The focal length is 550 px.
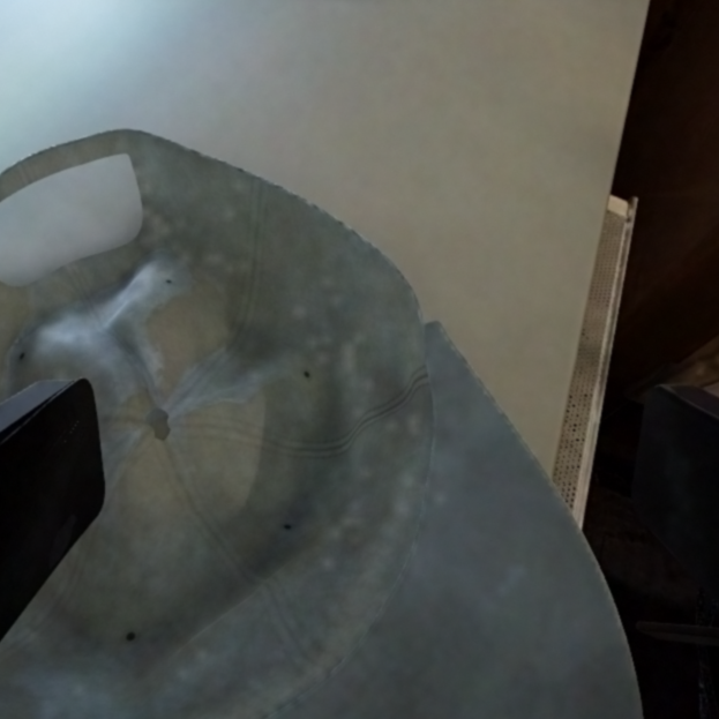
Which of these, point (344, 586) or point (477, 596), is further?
point (344, 586)

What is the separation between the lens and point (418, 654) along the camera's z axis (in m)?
0.148

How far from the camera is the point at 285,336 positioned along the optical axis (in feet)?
0.860

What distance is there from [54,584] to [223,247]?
15.4 cm

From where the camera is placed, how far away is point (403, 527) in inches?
6.73

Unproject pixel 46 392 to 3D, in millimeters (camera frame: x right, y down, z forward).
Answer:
(-44, 5, 78)

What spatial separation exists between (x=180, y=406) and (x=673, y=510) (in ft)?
0.553

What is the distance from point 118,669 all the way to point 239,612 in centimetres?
4.7

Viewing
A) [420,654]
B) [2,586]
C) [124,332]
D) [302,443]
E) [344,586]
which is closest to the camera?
[2,586]

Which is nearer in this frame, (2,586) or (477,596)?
(2,586)

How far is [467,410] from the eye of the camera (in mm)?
175

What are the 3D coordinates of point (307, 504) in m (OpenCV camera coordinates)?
(-0.022, 0.061, 0.233)

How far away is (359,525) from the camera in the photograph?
196 mm

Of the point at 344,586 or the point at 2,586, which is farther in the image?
the point at 344,586

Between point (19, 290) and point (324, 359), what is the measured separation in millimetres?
136

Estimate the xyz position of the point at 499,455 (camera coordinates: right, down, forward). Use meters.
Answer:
(0.042, 0.029, 0.169)

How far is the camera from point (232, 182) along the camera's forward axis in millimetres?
238

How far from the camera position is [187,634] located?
194 mm

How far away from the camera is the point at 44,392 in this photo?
78 millimetres

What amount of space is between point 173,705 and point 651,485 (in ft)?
0.466

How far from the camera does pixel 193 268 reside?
0.261 meters

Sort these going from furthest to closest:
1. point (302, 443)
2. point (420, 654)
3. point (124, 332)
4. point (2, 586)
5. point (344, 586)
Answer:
point (302, 443)
point (124, 332)
point (344, 586)
point (420, 654)
point (2, 586)

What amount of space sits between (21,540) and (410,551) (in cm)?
11.9
